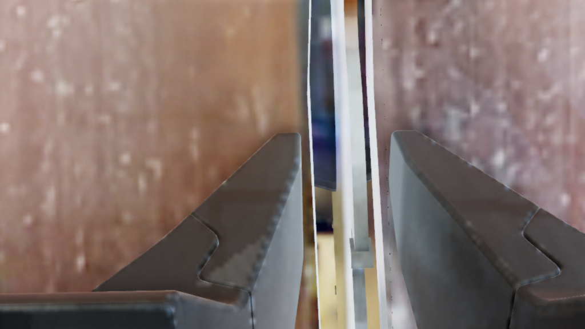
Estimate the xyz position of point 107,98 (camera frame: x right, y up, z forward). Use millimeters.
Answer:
(-35, 13, 130)

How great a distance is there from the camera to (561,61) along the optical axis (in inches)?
4.92

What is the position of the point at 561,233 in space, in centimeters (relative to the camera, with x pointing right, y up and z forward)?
(2.9, -0.7, 7.2)

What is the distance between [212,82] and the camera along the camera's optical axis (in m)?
0.128

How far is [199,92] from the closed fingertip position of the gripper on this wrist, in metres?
0.033

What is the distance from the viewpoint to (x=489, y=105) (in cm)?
12.6

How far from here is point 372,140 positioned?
141mm

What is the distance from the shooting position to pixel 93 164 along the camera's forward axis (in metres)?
0.131

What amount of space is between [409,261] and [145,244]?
56mm

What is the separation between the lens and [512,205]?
0.079 meters

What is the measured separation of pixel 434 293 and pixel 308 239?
0.148 feet

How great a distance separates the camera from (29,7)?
0.423ft

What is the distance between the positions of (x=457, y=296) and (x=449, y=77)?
0.058m

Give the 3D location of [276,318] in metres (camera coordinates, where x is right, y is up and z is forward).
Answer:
(-0.002, -0.018, 0.080)

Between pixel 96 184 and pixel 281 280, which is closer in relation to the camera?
pixel 281 280

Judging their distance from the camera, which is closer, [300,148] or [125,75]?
[300,148]

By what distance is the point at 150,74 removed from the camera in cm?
12.9

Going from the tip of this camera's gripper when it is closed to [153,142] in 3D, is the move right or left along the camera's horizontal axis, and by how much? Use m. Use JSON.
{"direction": "left", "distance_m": 0.035}

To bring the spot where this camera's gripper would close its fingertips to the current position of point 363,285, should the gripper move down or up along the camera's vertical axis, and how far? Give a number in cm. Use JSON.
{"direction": "down", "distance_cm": 2.0}

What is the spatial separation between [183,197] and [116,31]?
0.111 ft

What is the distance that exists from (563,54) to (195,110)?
0.227 feet

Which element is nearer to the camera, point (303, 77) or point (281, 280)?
point (281, 280)

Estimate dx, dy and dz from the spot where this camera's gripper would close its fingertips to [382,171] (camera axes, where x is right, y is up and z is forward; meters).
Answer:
(0.008, -0.002, 0.014)

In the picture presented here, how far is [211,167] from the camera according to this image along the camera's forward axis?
0.130 metres

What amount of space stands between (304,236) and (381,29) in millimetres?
41
